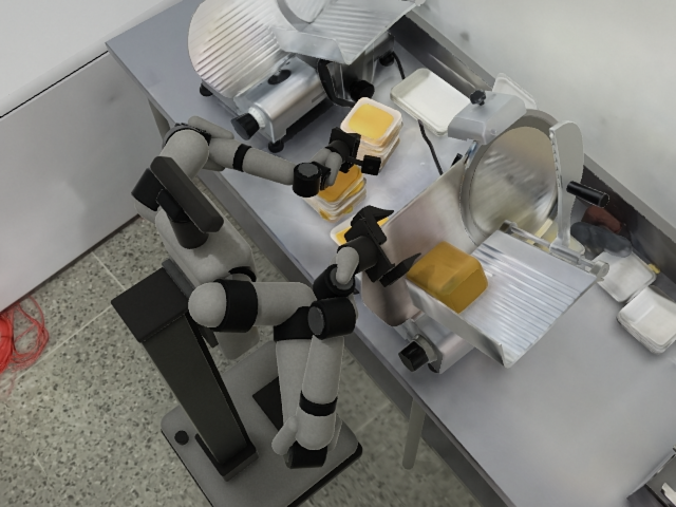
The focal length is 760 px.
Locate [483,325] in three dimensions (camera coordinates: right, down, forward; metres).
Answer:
(0.287, 0.143, 1.496)

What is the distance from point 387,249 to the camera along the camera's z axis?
59.86 inches

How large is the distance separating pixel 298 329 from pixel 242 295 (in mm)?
134

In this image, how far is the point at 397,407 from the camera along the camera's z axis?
236.3cm

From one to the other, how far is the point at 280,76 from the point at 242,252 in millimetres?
765

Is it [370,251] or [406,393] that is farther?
[406,393]

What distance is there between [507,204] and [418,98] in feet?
1.82

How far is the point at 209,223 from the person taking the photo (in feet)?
4.11

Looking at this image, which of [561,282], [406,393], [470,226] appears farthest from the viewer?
[406,393]

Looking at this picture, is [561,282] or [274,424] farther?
[274,424]

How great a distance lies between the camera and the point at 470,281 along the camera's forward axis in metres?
1.51

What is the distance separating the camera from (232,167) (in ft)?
5.74

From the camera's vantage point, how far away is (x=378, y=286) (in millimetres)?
1542

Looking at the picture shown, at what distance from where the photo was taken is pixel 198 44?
72.51 inches

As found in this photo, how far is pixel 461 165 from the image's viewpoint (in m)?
1.55

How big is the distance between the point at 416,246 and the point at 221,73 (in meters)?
0.72

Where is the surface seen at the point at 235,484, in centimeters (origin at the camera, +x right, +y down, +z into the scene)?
(-31.3, 70.3, 230.9)

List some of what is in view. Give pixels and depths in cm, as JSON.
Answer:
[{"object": "red twine", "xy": [8, 325], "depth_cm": 276.3}, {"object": "silver deli slicer", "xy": [510, 324], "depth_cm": 147.2}, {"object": "large foam tray", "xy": [425, 91], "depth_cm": 210.7}, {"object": "cheese tray", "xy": [367, 124], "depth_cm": 194.8}, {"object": "yellow cheese block", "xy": [440, 268], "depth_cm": 153.2}, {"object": "grey cloth", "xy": [605, 239], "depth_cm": 182.9}]
